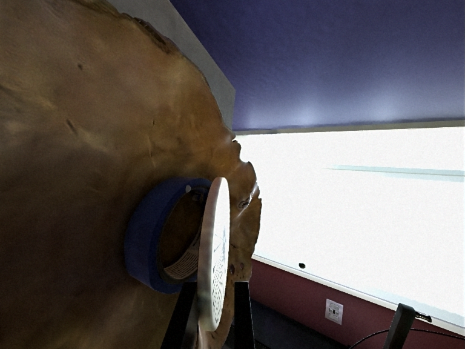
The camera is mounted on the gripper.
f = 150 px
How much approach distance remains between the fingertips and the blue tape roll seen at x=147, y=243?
Around 0.016 m forward.
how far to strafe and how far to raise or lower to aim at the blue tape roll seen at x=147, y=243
Shift 0.044 m left and 0.021 m up.
